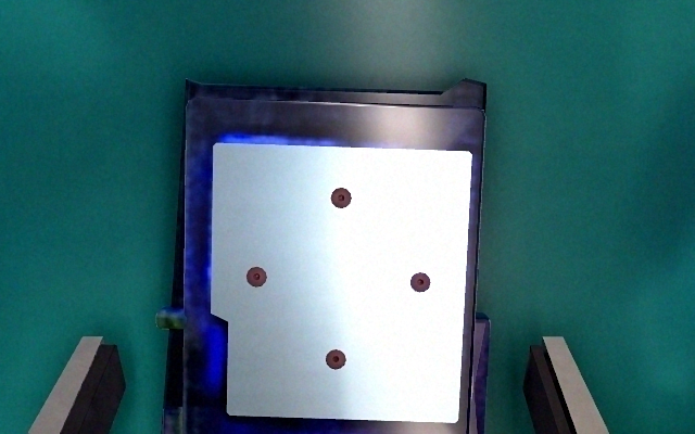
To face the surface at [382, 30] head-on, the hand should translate one centimetre to the right and six centimetres up.
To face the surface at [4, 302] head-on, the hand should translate seven centimetres to the left and zero centimetres up.
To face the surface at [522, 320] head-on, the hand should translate four centimetres to the right and zero centimetres up.
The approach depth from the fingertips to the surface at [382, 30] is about four centimetres.
